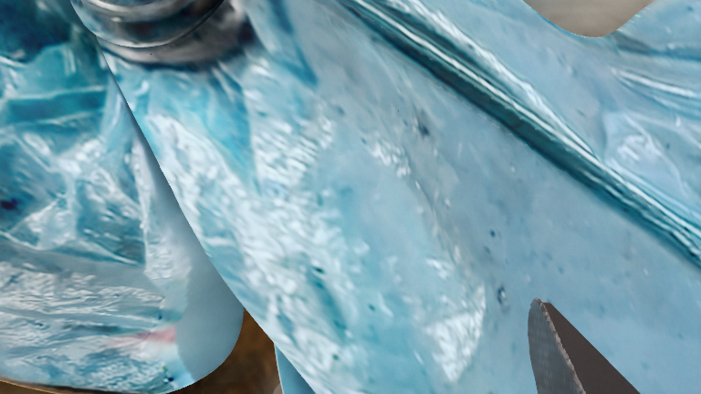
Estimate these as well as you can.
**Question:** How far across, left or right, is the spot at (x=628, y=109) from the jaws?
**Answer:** To line the gripper up with the spot at (x=628, y=109), it needs to move 91 mm to the right.

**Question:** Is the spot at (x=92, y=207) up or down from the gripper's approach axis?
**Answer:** For pointing at the spot at (x=92, y=207), the required vertical shift in the gripper's own frame is down.

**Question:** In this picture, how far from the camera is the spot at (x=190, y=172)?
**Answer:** The distance from the camera to the spot at (x=190, y=172) is 209 mm.

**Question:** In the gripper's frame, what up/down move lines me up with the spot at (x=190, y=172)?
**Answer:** The up/down move of the end effector in its own frame that lines it up with the spot at (x=190, y=172) is 38 mm down.

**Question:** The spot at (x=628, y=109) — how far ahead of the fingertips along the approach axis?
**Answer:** The approach depth from the fingertips to the spot at (x=628, y=109) is about 127 mm.

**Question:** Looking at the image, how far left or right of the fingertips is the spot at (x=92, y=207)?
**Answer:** Measured left/right from the fingertips, the spot at (x=92, y=207) sits 62 mm to the left.

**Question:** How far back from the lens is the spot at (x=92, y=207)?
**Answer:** By my estimate, the spot at (x=92, y=207) is 228 mm from the camera.

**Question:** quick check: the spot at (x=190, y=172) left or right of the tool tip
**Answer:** Horizontally, the spot at (x=190, y=172) is offset from the gripper to the left.

